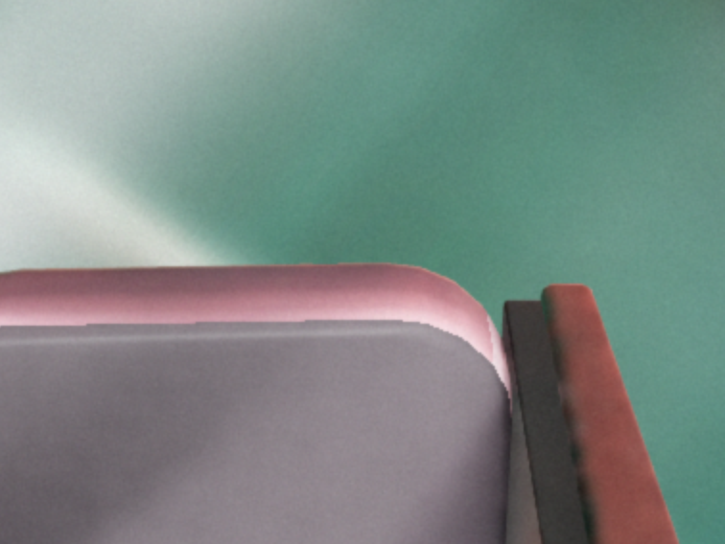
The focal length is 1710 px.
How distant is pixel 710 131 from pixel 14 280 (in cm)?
15.6

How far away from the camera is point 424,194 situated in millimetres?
260

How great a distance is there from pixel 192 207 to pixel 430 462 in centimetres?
12.8

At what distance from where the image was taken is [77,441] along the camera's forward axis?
0.431 ft

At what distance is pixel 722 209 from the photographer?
26.7 cm

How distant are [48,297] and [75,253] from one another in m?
0.126

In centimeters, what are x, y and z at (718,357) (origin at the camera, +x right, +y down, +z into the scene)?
(5.6, 1.3, 27.1)

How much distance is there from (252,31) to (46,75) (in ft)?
0.101

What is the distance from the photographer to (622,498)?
0.115 m

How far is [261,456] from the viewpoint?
0.133m

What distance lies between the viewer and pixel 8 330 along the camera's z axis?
0.417ft

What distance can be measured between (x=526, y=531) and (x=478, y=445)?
1.2cm

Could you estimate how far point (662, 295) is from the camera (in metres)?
0.268

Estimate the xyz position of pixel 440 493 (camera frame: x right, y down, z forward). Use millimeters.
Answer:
(6, 17, 135)

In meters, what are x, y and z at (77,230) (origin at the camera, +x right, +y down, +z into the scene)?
(-0.042, -0.006, 0.254)

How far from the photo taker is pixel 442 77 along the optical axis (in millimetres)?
257

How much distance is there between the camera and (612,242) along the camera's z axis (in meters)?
0.265

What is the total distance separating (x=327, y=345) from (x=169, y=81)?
0.430 feet
